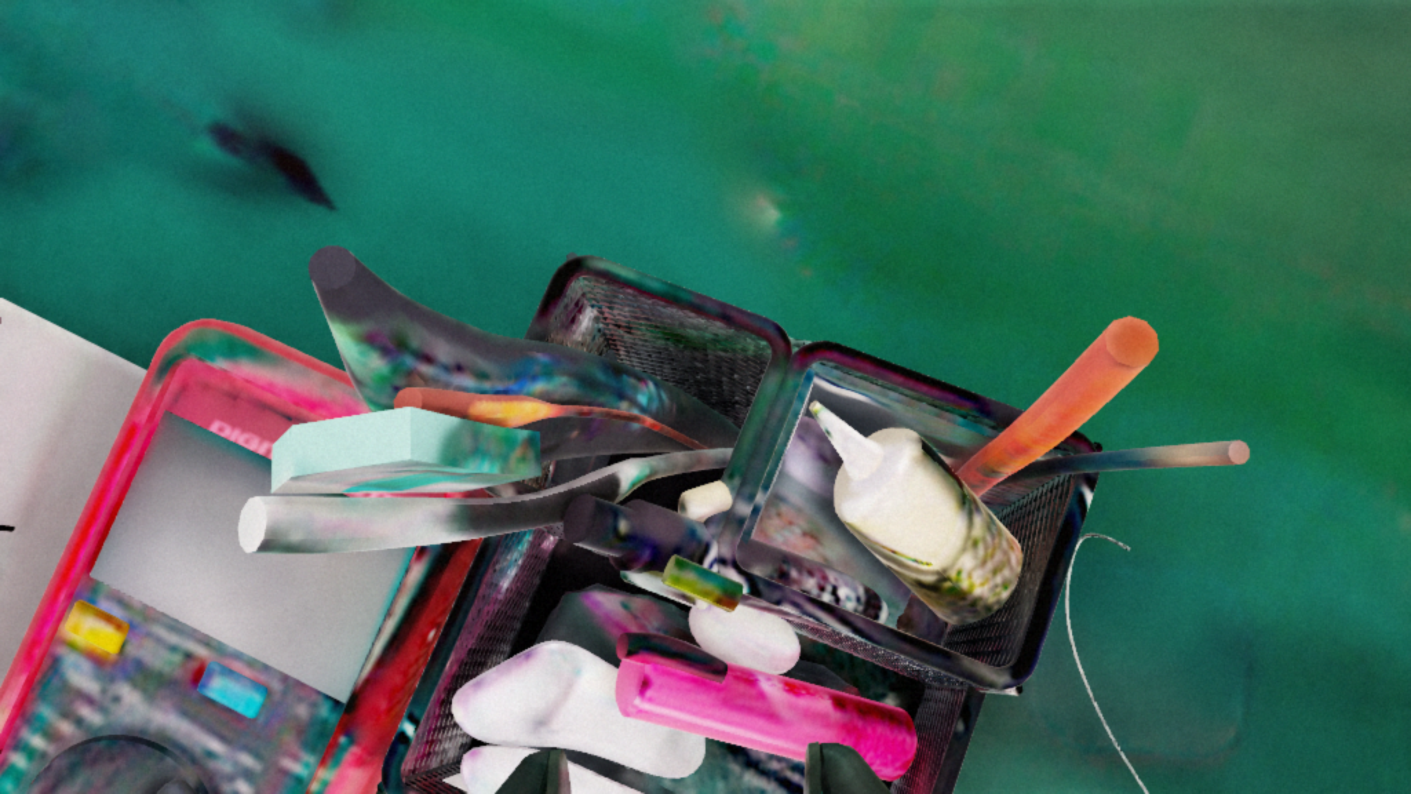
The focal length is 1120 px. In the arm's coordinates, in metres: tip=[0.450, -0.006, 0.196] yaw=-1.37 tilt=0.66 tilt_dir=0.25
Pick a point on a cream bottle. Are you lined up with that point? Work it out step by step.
Cream bottle: pixel (951, 572)
Going straight down, the gripper lands at: (717, 730)
Offset right in the image ≈ 0.044 m
Offset up in the image ≈ 0.028 m
Image right, in the arm's axes = (cos(yaw), sin(yaw)) = (cos(-1.37), sin(-1.37)) = (0.199, -0.980)
Image up, in the arm's axes = (-sin(yaw), cos(yaw)) = (0.980, 0.199)
Move = offset right × image right + offset up × image up = 0.044 × (0.199, -0.980) + 0.028 × (0.980, 0.199) = (0.036, -0.038) m
Target = tip + move = (0.450, -0.006) + (0.036, -0.038) = (0.486, -0.044) m
Distance to move = √(0.036² + (-0.038)²) = 0.052 m
Lined up (within 0.02 m)? 0.052 ≥ 0.02, so no
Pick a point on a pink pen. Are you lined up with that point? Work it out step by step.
Pink pen: pixel (696, 692)
Going straight down, the gripper lands at: (717, 730)
Offset right in the image ≈ -0.004 m
Offset up in the image ≈ 0.008 m
Image right, in the arm's axes = (cos(yaw), sin(yaw)) = (cos(-1.37), sin(-1.37)) = (0.199, -0.980)
Image up, in the arm's axes = (-sin(yaw), cos(yaw)) = (0.980, 0.199)
Move = offset right × image right + offset up × image up = -0.004 × (0.199, -0.980) + 0.008 × (0.980, 0.199) = (0.007, 0.006) m
Target = tip + move = (0.450, -0.006) + (0.007, 0.006) = (0.457, 0.000) m
Distance to move = √(0.007² + 0.006²) = 0.009 m
Lined up (within 0.02 m)? 0.009 < 0.02, so yes
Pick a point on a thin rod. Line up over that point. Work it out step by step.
Thin rod: pixel (1163, 458)
Going straight down, the gripper lands at: (717, 730)
Offset right in the image ≈ 0.067 m
Offset up in the image ≈ 0.039 m
Image right, in the arm's axes = (cos(yaw), sin(yaw)) = (cos(-1.37), sin(-1.37)) = (0.199, -0.980)
Image up, in the arm's axes = (-sin(yaw), cos(yaw)) = (0.980, 0.199)
Move = offset right × image right + offset up × image up = 0.067 × (0.199, -0.980) + 0.039 × (0.980, 0.199) = (0.052, -0.058) m
Target = tip + move = (0.450, -0.006) + (0.052, -0.058) = (0.502, -0.064) m
Distance to move = √(0.052² + (-0.058)²) = 0.078 m
Lined up to begin with (within 0.02 m)? 0.078 ≥ 0.02, so no
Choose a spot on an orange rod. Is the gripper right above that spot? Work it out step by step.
Orange rod: pixel (1065, 416)
Going straight down, the gripper lands at: (717, 730)
Offset right in the image ≈ 0.054 m
Offset up in the image ≈ 0.046 m
Image right, in the arm's axes = (cos(yaw), sin(yaw)) = (cos(-1.37), sin(-1.37)) = (0.199, -0.980)
Image up, in the arm's axes = (-sin(yaw), cos(yaw)) = (0.980, 0.199)
Move = offset right × image right + offset up × image up = 0.054 × (0.199, -0.980) + 0.046 × (0.980, 0.199) = (0.056, -0.044) m
Target = tip + move = (0.450, -0.006) + (0.056, -0.044) = (0.506, -0.050) m
Distance to move = √(0.056² + (-0.044)²) = 0.071 m
Lined up (within 0.02 m)? 0.071 ≥ 0.02, so no
